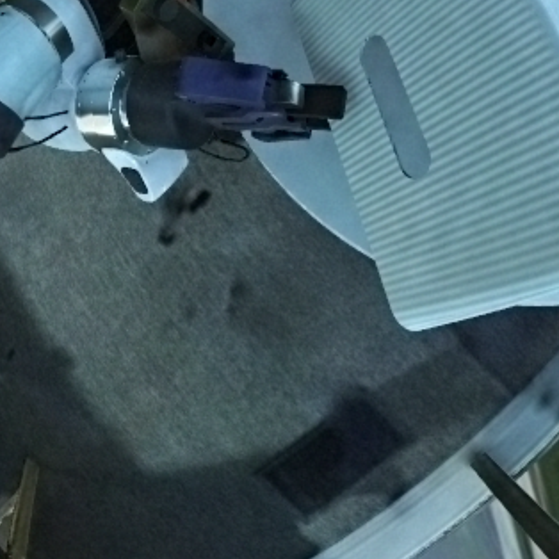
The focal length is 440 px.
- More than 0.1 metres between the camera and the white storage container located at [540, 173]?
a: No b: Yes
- b
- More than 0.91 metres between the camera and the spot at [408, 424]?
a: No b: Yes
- b
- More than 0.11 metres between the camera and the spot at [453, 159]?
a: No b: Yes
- b
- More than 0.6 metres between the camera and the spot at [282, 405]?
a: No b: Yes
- b
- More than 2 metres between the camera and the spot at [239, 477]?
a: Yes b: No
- b
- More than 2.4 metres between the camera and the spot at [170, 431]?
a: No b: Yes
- a
